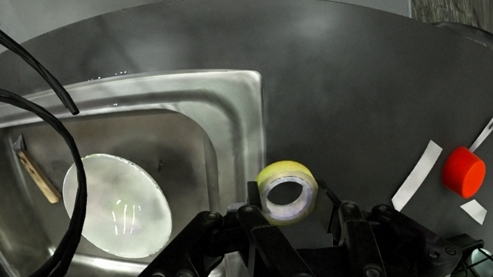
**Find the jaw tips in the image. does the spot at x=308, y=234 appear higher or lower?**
The spot at x=308, y=234 is lower in the image.

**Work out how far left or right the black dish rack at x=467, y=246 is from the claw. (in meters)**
Roughly 0.286 m right.

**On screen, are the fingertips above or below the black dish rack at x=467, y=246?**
The fingertips appear above the black dish rack at x=467, y=246 in the picture.

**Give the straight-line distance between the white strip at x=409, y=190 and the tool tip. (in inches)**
6.6 in in a straight line.

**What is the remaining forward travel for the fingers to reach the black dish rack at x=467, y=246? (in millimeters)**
About 9 mm along the axis.

